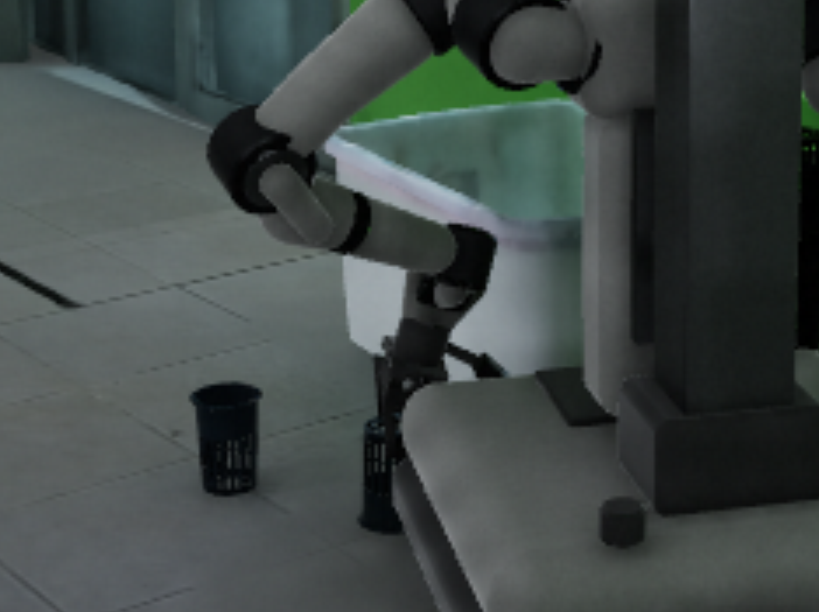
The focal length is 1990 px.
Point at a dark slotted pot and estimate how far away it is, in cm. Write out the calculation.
Position in the image: (232, 421)
Edges: (225, 382), (225, 495)
Size in pixels = 495 - 382 = 113 px
Actual size ~ 13.0 cm
Distance = focal length * actual size / size in pixels = 1990 * 13.0 / 113 = 228.9 cm
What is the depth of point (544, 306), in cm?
225.1
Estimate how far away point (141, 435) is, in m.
2.42
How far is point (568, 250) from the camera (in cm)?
225.0
